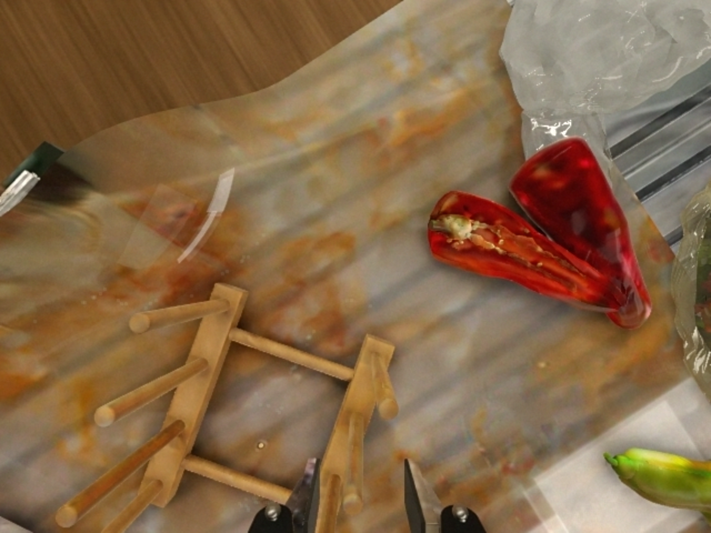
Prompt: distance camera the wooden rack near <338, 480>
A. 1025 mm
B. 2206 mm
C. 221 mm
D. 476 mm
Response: C. 221 mm

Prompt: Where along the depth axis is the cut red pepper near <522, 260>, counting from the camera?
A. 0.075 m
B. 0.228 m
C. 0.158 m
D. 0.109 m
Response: B. 0.228 m

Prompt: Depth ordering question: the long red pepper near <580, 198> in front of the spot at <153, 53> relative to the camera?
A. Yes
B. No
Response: A. Yes

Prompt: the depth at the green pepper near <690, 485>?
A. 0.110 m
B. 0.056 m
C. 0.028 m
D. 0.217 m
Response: D. 0.217 m

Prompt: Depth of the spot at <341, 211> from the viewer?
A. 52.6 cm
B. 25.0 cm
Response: B. 25.0 cm

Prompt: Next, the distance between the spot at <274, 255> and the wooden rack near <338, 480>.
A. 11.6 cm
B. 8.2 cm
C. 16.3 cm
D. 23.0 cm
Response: C. 16.3 cm

